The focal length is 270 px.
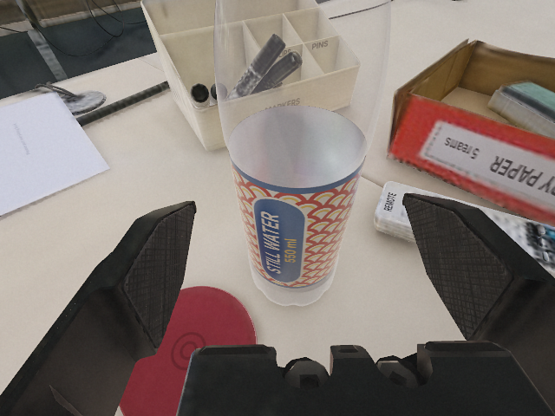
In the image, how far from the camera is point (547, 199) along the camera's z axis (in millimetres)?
226

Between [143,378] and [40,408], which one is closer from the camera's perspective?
[40,408]

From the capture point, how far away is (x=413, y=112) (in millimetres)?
260

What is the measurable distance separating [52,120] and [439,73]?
48.2cm

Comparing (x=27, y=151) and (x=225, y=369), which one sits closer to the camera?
(x=225, y=369)

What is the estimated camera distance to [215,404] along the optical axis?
0.080ft

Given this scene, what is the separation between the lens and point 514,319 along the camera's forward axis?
0.203 ft

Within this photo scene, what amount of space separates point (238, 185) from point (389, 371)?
0.327 feet

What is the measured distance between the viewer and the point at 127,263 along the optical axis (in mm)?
63

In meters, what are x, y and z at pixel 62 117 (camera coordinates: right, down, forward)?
(-0.280, -0.118, 0.345)

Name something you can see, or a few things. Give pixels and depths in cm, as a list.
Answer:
- black rod (161, 87): 41.3 cm
- clear water bottle (309, 161): 9.0 cm

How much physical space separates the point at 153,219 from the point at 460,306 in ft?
0.296

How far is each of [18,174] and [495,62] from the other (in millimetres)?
600

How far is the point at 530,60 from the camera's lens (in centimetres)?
33.7

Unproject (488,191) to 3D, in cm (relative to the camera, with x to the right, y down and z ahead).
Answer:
(20.1, -1.6, 25.2)

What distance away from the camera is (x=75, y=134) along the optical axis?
0.326 meters

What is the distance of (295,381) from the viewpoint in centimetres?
2.8

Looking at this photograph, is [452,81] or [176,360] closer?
[176,360]
